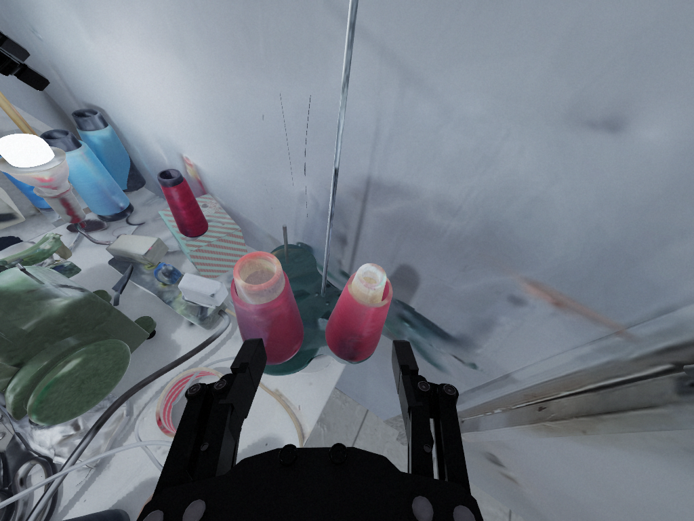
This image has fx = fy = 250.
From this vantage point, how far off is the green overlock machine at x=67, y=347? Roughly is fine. Approximately 28 cm.
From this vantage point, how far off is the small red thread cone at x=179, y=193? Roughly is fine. Approximately 38 cm.
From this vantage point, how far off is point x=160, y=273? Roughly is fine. Approximately 43 cm.
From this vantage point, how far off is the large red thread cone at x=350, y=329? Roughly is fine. Approximately 28 cm.
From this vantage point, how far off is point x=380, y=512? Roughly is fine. Approximately 6 cm.
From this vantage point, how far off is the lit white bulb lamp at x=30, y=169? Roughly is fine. Approximately 34 cm.
